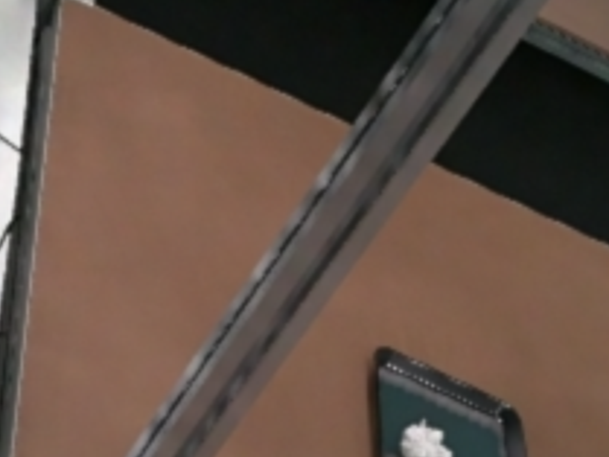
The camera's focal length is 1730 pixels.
Question: which of the spot at pixel (578, 330) and the spot at pixel (65, 417) does the camera see from farther away
A. the spot at pixel (578, 330) B. the spot at pixel (65, 417)
Answer: A

Question: which of the spot at pixel (158, 432) and the spot at pixel (190, 80) does the camera see from farther away
A. the spot at pixel (190, 80) B. the spot at pixel (158, 432)
Answer: A

Question: At what distance from the camera does the spot at pixel (479, 257) appear?
A. 2.4 m B. 5.0 m C. 0.5 m D. 1.1 m
Answer: A

Question: Checking: how far is the spot at pixel (479, 257) from the spot at pixel (563, 350)?
A. 0.2 m B. 0.7 m C. 0.3 m D. 0.5 m
Answer: A

Question: Find the distance between the spot at pixel (523, 240) and the camera.
A. 1.4 m B. 2.5 m
Answer: B

Question: Please tell me the depth of the spot at pixel (563, 350) as seen from the camera.
A. 1.2 m B. 2.3 m C. 0.3 m D. 0.6 m
Answer: B

Question: Work out how far the spot at pixel (578, 330) is from the spot at pixel (158, 432).
A. 0.2 m B. 0.7 m C. 0.4 m D. 1.2 m
Answer: D

Question: Measure the spot at pixel (190, 80) to the spot at pixel (65, 417), straight line.
A. 0.5 m B. 0.2 m C. 0.3 m D. 0.8 m
Answer: D

